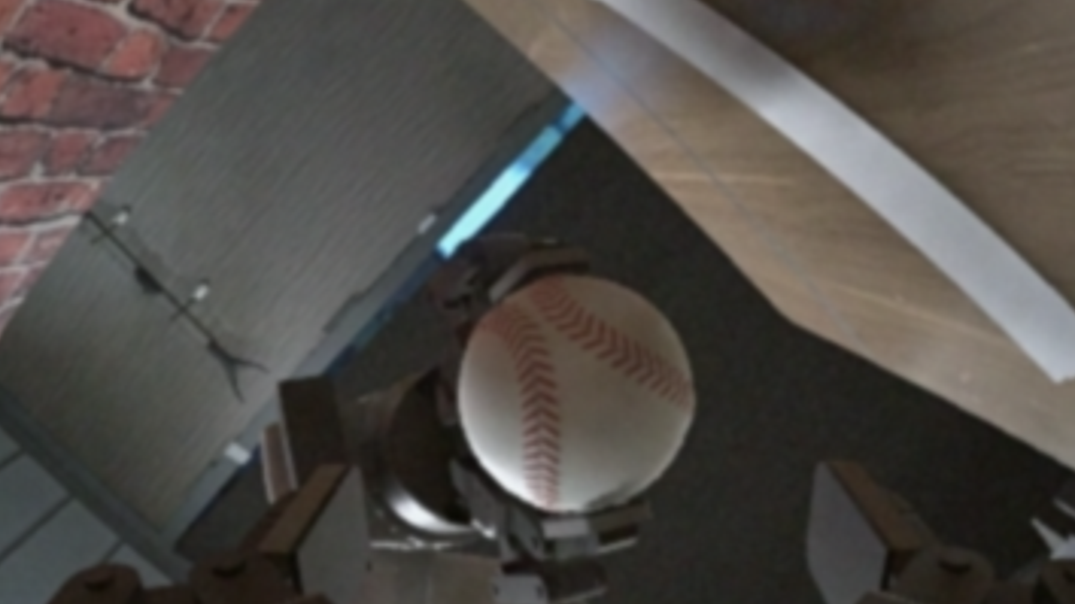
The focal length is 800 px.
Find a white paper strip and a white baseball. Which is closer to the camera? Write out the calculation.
White paper strip: at (952, 235), depth ≈ 30.2 cm
White baseball: at (563, 390), depth ≈ 21.7 cm
Depths: 21.7 < 30.2
Closer to the camera: white baseball
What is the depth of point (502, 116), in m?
1.881
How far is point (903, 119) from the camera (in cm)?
26.2
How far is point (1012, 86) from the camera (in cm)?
18.7
